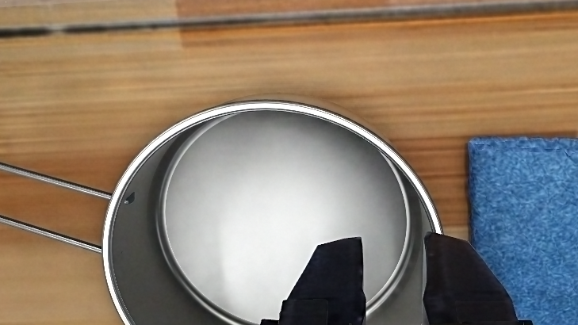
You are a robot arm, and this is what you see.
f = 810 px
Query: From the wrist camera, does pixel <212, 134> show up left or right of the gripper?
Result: left
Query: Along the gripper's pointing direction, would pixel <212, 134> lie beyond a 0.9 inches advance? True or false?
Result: True.
